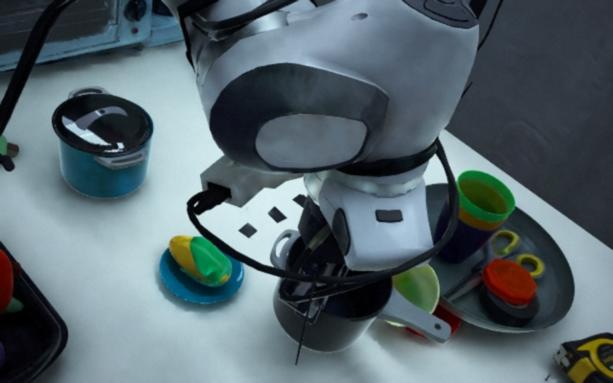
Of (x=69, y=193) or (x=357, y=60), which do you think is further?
(x=69, y=193)

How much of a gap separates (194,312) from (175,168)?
0.235 metres

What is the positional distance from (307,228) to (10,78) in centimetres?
62.1

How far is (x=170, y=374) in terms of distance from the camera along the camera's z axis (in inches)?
26.76

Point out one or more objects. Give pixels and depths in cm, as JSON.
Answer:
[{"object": "green cup", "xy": [476, 188], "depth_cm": 85.6}, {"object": "teal pot", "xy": [102, 182], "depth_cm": 79.7}, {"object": "lid", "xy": [122, 127], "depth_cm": 79.1}, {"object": "toy corn", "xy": [206, 255], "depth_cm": 74.5}]

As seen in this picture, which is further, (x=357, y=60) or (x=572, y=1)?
(x=572, y=1)

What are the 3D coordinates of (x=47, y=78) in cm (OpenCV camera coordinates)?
(-37.9, -16.5, 96.6)

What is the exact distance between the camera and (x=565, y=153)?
1427 millimetres

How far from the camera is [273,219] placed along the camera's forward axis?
0.869m

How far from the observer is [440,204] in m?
0.944

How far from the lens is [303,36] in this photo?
15.32 inches

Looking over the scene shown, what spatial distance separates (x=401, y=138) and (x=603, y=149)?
1097mm

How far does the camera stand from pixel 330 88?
1.272 ft

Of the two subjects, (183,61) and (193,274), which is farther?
(183,61)

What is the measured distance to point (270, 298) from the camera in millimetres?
778

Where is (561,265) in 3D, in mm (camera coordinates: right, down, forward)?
(345, 100, 893)

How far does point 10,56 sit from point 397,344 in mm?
638

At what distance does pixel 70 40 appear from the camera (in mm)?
947
